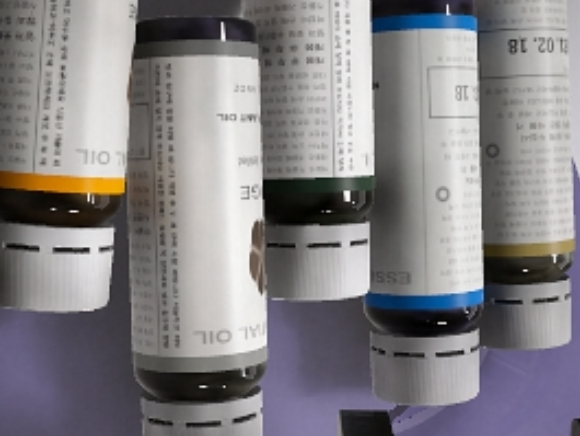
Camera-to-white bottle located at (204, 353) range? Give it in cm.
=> 18.3 centimeters
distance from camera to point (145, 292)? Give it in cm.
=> 18.6 centimeters
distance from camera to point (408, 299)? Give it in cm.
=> 20.7 centimeters
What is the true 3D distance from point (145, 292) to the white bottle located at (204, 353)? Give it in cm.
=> 1.4 centimeters
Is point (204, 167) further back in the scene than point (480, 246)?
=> no
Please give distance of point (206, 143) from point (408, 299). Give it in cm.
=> 5.2 centimeters
